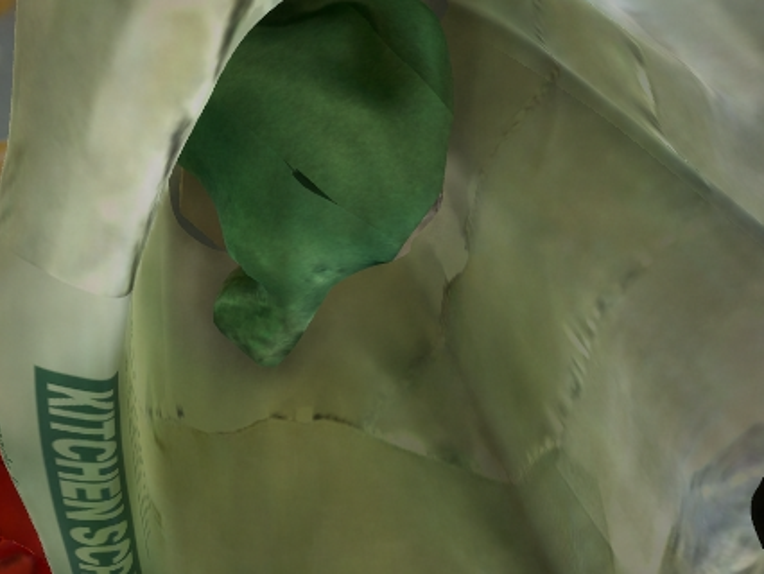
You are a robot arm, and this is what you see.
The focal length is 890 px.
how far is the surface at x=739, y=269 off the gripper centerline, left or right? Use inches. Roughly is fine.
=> Right: 4 inches.
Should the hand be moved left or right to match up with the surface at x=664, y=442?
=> Right.
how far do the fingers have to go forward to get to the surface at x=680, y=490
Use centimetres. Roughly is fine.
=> ~6 centimetres.
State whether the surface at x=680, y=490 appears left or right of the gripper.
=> Right.
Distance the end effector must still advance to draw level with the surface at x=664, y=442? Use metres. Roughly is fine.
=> ~0.07 metres.
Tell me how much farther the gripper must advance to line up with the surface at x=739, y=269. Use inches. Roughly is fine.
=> ~4 inches.
